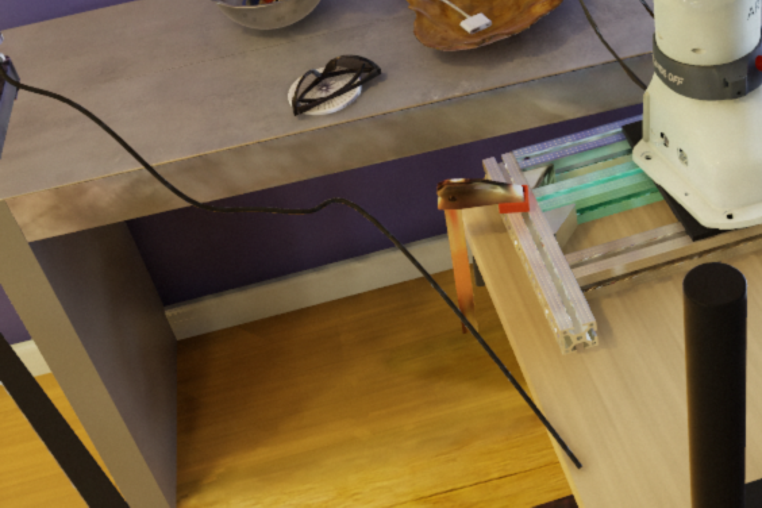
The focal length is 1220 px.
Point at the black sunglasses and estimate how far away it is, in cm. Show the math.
Location: (310, 79)
Endpoints: (292, 98), (371, 60)
Size in the image = √((371 - 292)² + (98 - 60)²) = 88 px
Actual size ≈ 12.5 cm
Depth = focal length · actual size / size in the image = 1220 · 12.5 / 88 = 173.3 cm
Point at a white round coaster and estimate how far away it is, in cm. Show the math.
Location: (345, 99)
Endpoints: (311, 114), (359, 93)
Size in the image = √((359 - 311)² + (114 - 93)²) = 52 px
Actual size ≈ 7.1 cm
Depth = focal length · actual size / size in the image = 1220 · 7.1 / 52 = 166.6 cm
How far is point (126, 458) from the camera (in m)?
2.02
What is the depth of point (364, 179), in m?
2.32
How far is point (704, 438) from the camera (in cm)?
63.0
